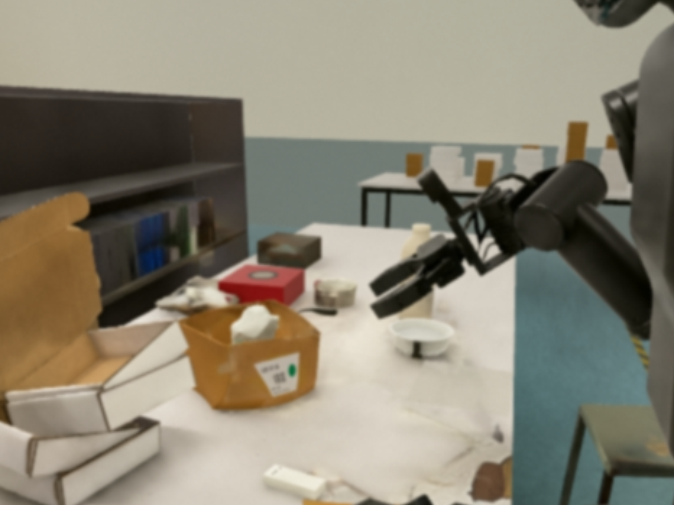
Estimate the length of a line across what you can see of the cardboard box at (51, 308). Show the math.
Actual size ≈ 27.6 cm
Opposite edges: (13, 215), (86, 391)
Size in pixels = √((86 - 13)² + (391 - 215)²) = 191 px
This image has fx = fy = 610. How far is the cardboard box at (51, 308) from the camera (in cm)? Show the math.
Depth = focal length × actual size / size in pixels = 610 × 27.6 / 191 = 88.1 cm
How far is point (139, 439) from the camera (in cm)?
101.8
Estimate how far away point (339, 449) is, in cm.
109.0
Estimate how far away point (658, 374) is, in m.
0.55
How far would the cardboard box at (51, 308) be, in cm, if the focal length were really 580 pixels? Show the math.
Depth = focal length × actual size / size in pixels = 580 × 27.6 / 191 = 83.8 cm
